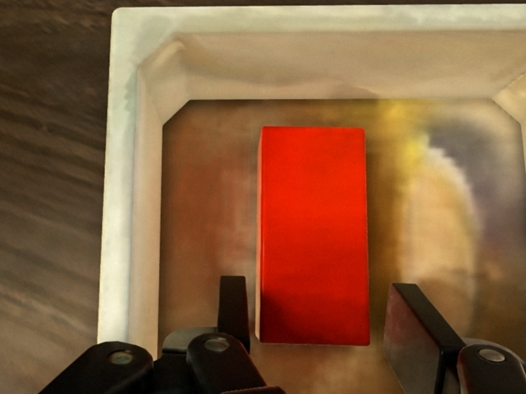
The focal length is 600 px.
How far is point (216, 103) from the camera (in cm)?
20.2
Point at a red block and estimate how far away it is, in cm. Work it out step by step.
Location: (315, 243)
Edge pixels: (312, 344), (315, 126)
Apparent size = √((315 - 312)² + (344 - 126)²) = 218 px
Actual size ≈ 5.9 cm
Distance from the camera = focal length · actual size / apparent size = 600 · 5.9 / 218 = 16.2 cm
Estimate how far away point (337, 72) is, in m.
0.177
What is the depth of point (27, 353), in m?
0.195
